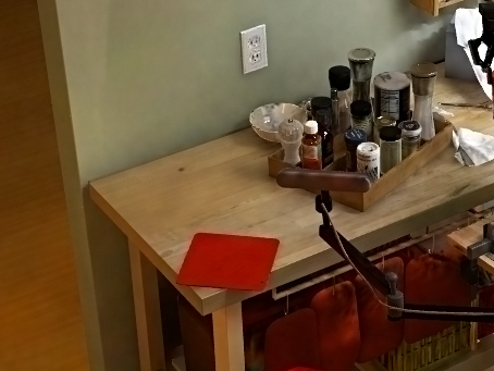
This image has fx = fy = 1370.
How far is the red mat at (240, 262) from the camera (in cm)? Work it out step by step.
Physical size ≈ 18.7 cm
Opposite edges: (185, 258), (272, 265)
Apparent size = √((272 − 185)² + (265 − 258)²) = 87 px
Depth = focal length × physical size ÷ apparent size = 1370 × 18.7 ÷ 87 = 294.5 cm
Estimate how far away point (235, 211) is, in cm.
301.1
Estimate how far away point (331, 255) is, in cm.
288.7
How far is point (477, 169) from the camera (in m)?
3.110
